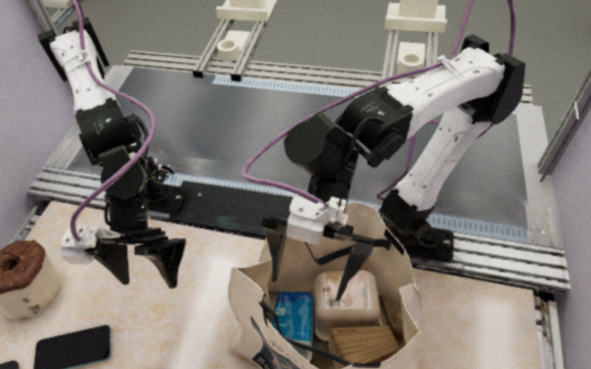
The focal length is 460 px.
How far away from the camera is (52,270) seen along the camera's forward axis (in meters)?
0.929

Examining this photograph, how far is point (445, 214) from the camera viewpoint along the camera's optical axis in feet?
3.436

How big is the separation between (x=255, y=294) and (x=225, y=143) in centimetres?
62.2

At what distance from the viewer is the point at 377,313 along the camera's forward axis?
2.602 feet

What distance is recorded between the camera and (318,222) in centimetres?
52.9

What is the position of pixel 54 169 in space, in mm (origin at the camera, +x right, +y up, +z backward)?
(-639, 39, -1179)

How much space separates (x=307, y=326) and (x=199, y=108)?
2.454ft

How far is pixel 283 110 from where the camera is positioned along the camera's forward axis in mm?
1284

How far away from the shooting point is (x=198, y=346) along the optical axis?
87.5 centimetres

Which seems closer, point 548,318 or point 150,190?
point 548,318

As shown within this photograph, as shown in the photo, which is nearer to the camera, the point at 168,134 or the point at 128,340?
the point at 128,340

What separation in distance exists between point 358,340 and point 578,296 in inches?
17.48

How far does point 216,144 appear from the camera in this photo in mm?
1213

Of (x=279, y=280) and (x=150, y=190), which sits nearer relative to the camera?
(x=279, y=280)

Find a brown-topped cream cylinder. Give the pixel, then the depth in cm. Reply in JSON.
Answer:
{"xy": [32, 270], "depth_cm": 86.4}

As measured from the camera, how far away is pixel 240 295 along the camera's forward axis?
0.708m

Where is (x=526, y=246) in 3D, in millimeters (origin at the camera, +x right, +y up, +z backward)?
(475, -128, -992)

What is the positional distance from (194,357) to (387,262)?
403 millimetres
